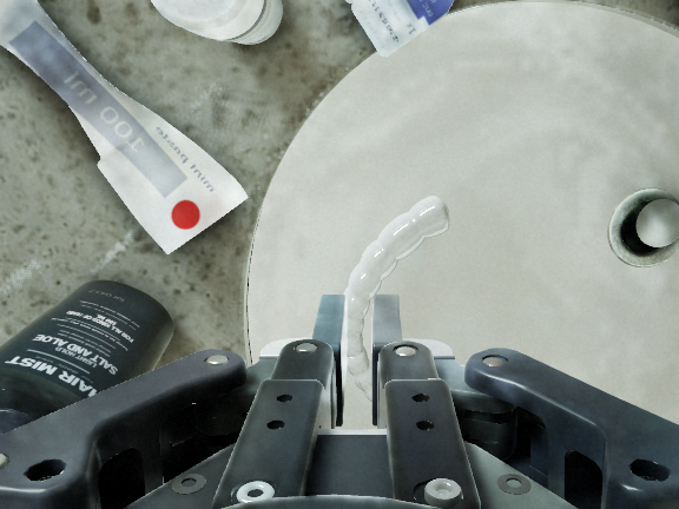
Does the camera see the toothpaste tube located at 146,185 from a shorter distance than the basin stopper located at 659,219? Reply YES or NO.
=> YES.
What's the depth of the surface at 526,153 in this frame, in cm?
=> ~49.4 centimetres.
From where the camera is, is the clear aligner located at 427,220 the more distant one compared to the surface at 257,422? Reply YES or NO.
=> YES.
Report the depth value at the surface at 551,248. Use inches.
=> ~20.4 inches.
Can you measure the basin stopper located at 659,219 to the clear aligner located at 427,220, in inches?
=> ~15.2 inches.
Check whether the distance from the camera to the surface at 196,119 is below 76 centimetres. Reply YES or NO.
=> YES.
